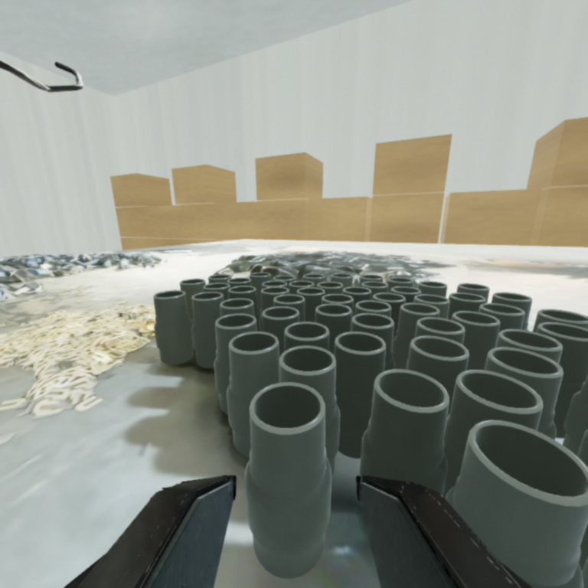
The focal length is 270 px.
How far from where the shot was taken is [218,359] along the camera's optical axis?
135 mm

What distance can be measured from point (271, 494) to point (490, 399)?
0.077 metres

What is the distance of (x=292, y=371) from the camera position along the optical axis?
0.090 metres

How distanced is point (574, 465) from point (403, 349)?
0.323 ft

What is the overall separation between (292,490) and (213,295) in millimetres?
148

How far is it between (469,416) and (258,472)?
0.205 feet

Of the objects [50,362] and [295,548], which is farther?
[50,362]

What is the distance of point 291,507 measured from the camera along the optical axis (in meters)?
0.068

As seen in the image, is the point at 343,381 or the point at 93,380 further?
the point at 93,380

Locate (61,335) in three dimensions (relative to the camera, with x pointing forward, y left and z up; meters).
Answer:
(0.221, 0.193, -0.035)

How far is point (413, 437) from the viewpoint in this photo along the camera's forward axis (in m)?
0.073

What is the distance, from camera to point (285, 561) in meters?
0.074

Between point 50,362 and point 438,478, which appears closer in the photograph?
point 438,478

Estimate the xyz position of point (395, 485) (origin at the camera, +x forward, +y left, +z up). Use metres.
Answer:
(0.056, -0.021, -0.040)

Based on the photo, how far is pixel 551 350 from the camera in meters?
0.104

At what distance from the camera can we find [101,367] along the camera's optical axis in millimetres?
187

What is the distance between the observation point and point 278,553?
2.80 inches
